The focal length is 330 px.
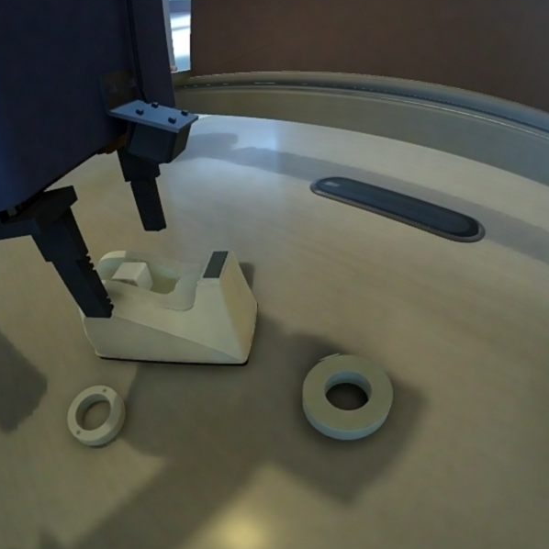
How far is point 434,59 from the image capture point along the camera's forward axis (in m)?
0.219

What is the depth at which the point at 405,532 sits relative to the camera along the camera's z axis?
104 mm

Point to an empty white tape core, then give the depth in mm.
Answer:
(74, 414), 157 mm

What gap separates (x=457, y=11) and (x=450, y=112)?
3.69 inches

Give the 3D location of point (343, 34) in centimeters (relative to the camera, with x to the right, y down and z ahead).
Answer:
(6.4, -23.9, 26.1)

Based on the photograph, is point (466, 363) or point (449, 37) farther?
point (449, 37)

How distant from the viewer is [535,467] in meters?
0.110

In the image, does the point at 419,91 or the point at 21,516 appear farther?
the point at 419,91

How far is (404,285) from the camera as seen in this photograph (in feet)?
0.766

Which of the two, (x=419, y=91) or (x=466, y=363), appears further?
(x=419, y=91)

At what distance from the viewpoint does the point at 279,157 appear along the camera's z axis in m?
0.490

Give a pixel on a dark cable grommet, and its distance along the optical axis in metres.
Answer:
(396,201), 0.342 metres

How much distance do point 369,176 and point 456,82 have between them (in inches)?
7.64

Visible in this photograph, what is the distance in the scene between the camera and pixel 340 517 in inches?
4.55

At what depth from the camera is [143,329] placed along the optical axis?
17.7 cm

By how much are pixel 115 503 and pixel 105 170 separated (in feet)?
1.946

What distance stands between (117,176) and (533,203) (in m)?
0.645

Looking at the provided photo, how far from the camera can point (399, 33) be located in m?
0.225

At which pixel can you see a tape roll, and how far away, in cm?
(316, 400), 15.4 cm

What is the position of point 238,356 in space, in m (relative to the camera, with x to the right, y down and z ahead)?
(-0.021, 0.047, 0.186)
